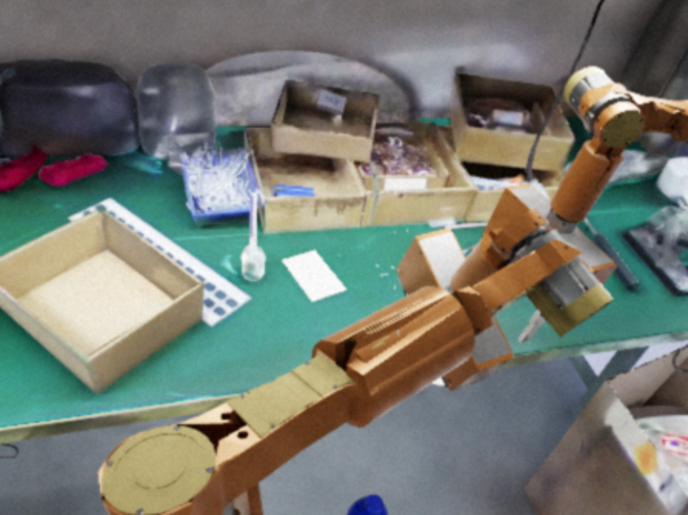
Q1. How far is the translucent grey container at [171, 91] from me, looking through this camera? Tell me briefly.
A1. I'd say 98.3 cm.

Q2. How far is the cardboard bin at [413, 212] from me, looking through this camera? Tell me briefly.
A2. I'd say 102.1 cm.

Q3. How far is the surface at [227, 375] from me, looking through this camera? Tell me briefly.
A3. I'd say 75.3 cm.

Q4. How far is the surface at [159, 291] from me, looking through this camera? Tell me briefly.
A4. I'd say 83.4 cm.

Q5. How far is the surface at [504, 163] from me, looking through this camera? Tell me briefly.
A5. I'd say 109.5 cm.

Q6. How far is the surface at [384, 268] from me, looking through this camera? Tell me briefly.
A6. I'd say 94.3 cm.

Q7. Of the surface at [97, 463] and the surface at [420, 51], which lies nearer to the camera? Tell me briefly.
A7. The surface at [420, 51] is closer to the camera.

